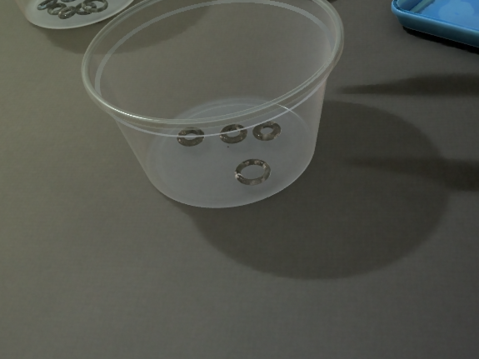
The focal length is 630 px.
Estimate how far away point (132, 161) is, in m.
0.333
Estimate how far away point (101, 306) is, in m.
0.268
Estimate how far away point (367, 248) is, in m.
0.265
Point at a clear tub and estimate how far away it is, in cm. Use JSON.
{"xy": [190, 108], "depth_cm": 35.4}
